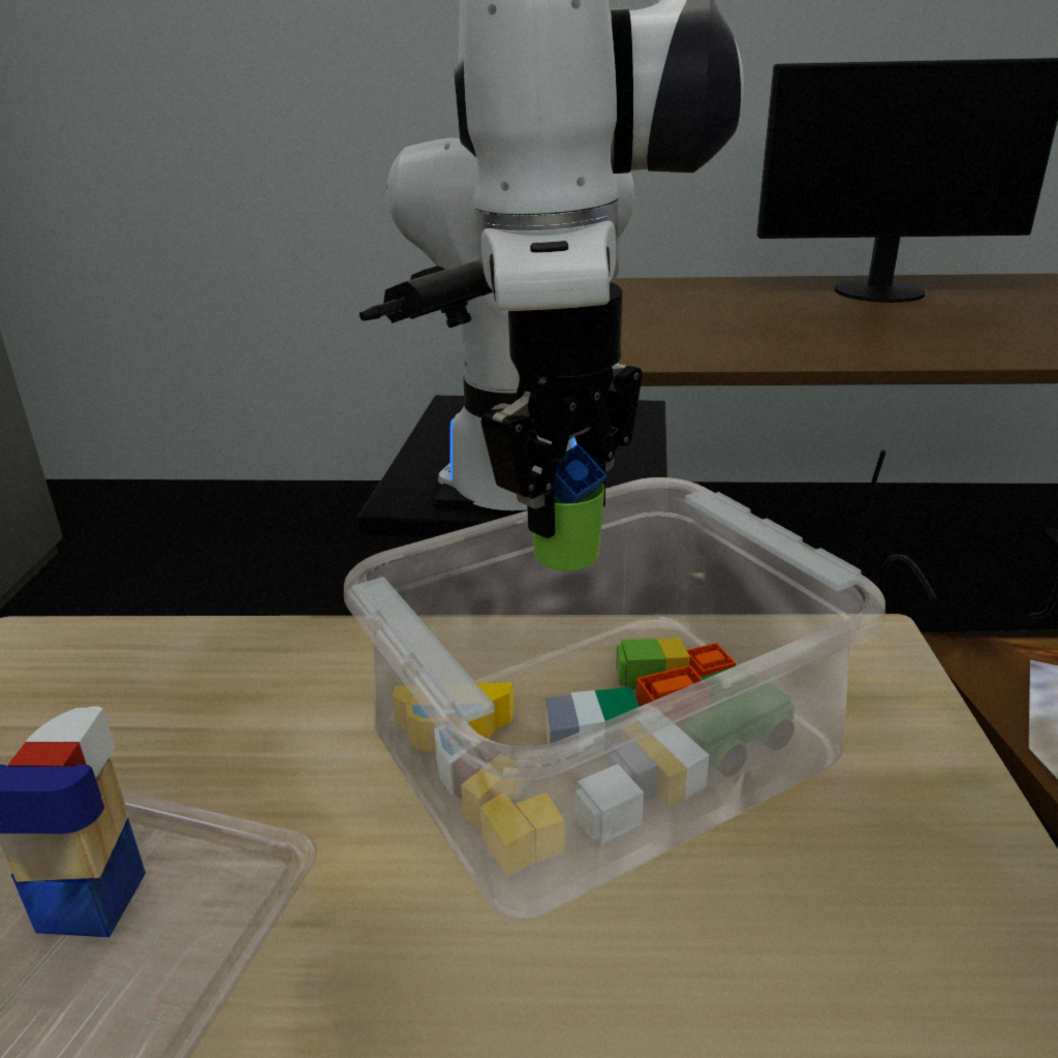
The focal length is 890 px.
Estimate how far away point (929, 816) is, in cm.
63.2
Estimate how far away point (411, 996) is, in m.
0.519
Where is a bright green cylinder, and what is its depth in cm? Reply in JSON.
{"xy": [568, 553], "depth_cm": 64.9}
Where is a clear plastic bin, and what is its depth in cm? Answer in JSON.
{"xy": [555, 804], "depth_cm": 52.4}
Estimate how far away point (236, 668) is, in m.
0.800
